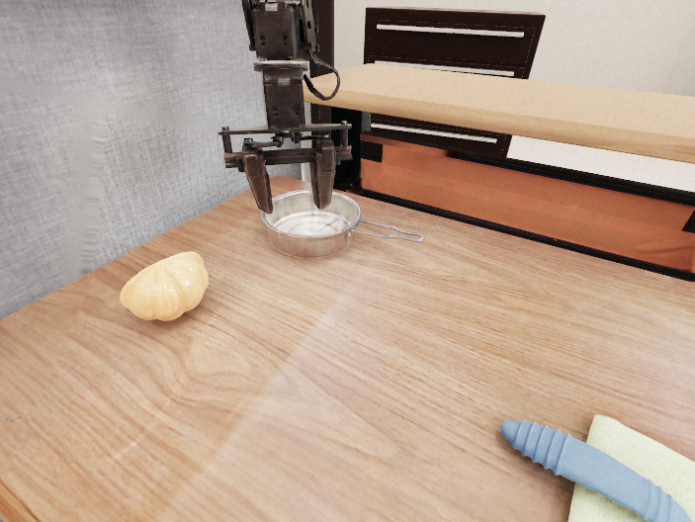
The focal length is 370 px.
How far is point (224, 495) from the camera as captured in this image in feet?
0.612

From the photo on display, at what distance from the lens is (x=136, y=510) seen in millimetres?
181

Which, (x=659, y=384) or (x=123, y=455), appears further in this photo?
(x=659, y=384)

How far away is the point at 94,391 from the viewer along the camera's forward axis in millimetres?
233

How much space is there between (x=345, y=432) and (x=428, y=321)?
0.363 feet

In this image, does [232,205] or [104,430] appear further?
[232,205]

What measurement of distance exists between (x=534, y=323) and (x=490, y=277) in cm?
6.0

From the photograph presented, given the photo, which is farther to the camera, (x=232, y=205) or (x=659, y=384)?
(x=232, y=205)

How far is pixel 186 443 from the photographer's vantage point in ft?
0.681

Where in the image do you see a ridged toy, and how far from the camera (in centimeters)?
(174, 273), 26.2 centimeters

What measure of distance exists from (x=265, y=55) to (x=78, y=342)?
242 millimetres

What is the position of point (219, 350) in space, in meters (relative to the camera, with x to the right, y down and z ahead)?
(-0.089, 0.063, 0.261)

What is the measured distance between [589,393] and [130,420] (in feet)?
0.933

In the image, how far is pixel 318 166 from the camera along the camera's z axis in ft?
0.966

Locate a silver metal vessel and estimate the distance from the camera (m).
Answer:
[308, 233], 0.387 m

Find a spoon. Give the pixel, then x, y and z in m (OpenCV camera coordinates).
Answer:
(639, 489), at (0.136, 0.107, 0.171)

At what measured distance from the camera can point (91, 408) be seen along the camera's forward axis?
0.733ft

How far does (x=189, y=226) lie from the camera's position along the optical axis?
1.295 feet

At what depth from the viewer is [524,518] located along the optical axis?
0.180m

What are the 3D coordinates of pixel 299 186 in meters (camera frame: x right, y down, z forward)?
(-0.063, -0.098, 0.483)
